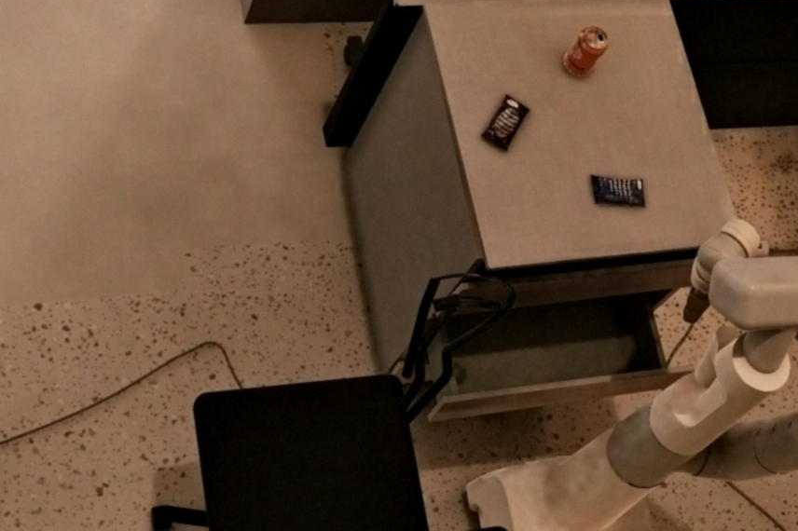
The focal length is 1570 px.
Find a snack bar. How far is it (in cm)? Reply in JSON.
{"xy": [636, 197], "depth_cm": 337.4}
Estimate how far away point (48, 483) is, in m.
3.594
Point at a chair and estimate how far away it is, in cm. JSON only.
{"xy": [323, 462], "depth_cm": 330.4}
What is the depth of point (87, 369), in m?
3.735
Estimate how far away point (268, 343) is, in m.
3.902
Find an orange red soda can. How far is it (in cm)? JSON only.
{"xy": [582, 49], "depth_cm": 339.4}
